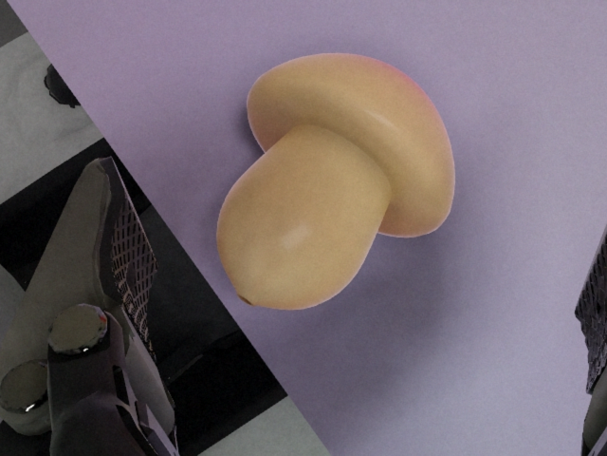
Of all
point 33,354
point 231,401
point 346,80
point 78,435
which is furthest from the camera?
point 231,401

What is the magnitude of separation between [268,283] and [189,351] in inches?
22.22

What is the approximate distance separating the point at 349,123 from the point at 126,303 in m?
0.080

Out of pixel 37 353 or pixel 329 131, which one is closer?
pixel 37 353

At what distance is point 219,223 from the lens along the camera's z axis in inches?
6.77

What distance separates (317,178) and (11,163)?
539 millimetres

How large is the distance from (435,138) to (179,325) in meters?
0.594

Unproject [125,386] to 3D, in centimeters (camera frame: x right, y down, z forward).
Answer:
(-2.3, 2.0, 8.3)

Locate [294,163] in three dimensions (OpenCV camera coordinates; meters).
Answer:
(-0.002, -0.017, 0.166)

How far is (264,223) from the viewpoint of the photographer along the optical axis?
6.28 inches

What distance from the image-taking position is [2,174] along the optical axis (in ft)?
2.043

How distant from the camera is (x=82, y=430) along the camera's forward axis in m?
0.070

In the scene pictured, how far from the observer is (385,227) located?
0.201 m

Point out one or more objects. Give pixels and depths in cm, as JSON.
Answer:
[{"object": "pale yellow mushroom", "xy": [388, 163], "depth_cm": 16.8}]

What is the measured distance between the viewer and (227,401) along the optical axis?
2.217ft

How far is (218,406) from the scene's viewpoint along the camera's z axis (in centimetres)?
67.8

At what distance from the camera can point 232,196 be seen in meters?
0.169

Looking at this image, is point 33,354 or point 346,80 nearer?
point 33,354
